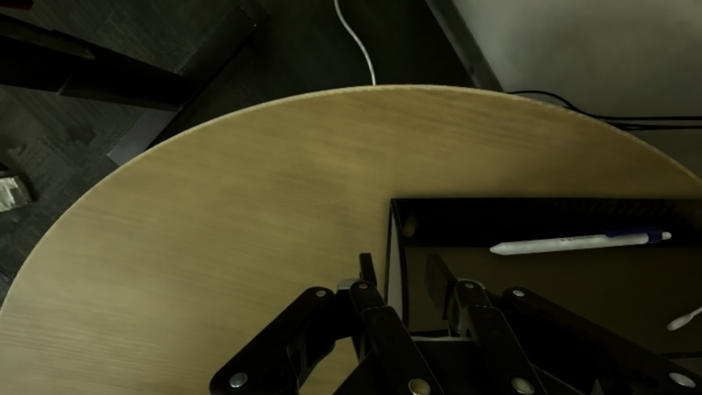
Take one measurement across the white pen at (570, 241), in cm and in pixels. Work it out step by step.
True span ≈ 14.4 cm
Edge pixels: (489, 248), (669, 233)
Span in the image = √((669 − 489)² + (248 − 233)²) = 181 px
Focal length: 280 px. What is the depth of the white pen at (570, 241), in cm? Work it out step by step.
Distance = focal length × true span / span in the image = 280 × 14.4 / 181 = 22.3 cm
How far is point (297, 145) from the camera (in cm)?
21.4
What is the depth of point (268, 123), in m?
0.209
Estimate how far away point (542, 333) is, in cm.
11.3
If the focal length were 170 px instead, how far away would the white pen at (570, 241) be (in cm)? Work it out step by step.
Distance = focal length × true span / span in the image = 170 × 14.4 / 181 = 13.5 cm
